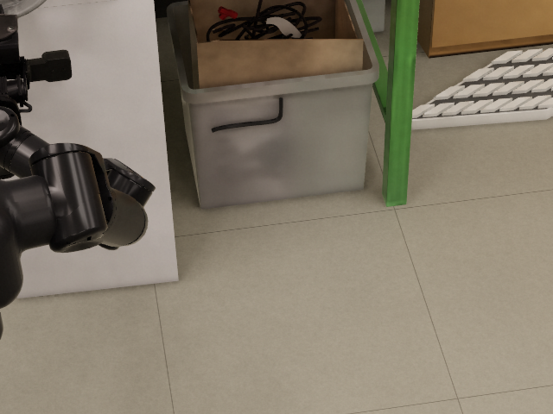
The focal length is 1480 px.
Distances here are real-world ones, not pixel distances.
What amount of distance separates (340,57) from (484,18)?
2.403ft

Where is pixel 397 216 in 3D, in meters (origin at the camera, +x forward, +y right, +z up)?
(3.576, 0.290, -0.022)

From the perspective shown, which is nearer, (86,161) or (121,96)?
(86,161)

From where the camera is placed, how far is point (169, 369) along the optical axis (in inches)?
127.15

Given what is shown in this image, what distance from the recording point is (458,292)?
3.387 metres

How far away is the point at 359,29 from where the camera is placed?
3.503 m

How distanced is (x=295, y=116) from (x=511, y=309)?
0.662 meters

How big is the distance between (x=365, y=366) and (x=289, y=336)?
0.607 ft

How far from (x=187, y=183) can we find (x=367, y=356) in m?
0.709

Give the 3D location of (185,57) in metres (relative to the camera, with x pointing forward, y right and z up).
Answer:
(3.675, -0.226, 0.371)

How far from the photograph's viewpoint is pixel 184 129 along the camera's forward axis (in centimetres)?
382.3

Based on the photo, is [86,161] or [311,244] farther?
[311,244]

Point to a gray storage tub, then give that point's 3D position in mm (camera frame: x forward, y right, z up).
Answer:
(308, 154), at (3532, 75, 124)

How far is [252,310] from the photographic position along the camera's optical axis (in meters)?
3.354

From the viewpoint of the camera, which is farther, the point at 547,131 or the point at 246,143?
the point at 547,131

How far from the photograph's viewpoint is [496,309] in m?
3.349

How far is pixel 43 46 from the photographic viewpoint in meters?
2.886

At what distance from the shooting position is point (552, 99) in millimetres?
3831

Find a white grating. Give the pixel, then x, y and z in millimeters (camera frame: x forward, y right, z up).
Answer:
(524,97), at (3857, 643, 286)
